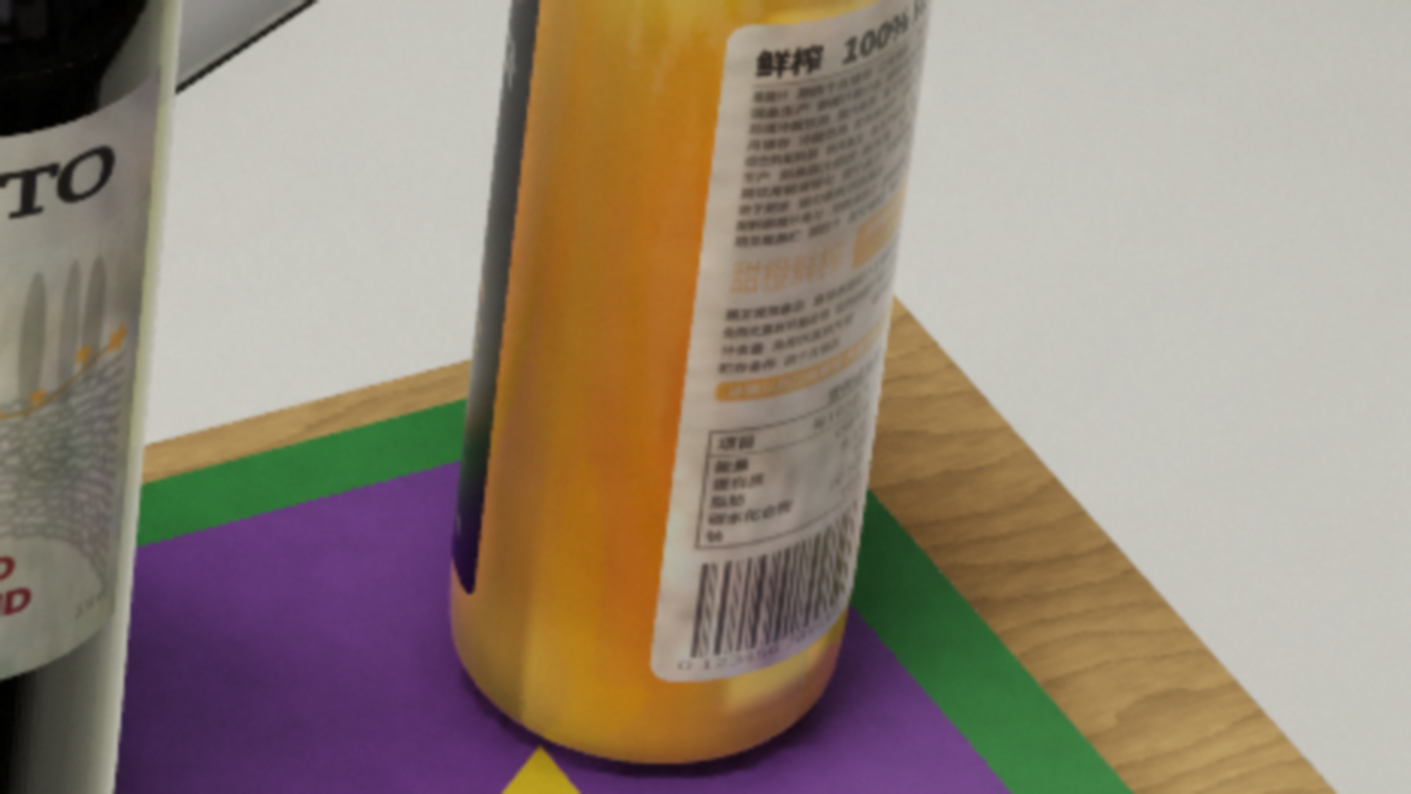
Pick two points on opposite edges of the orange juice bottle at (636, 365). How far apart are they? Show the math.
True span ~ 5.3 cm
Edge pixels: (472, 347), (880, 392)
Span in the image = sqrt((880 - 472)**2 + (392 - 347)**2) = 410 px
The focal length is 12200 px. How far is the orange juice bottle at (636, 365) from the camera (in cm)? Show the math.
Distance from the camera = focal length * true span / span in the image = 12200 * 5.3 / 410 = 157.7 cm
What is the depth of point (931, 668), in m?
1.622
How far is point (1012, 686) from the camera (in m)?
1.620
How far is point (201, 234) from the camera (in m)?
1.861
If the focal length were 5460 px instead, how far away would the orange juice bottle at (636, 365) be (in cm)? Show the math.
Distance from the camera = focal length * true span / span in the image = 5460 * 5.3 / 410 = 70.6 cm
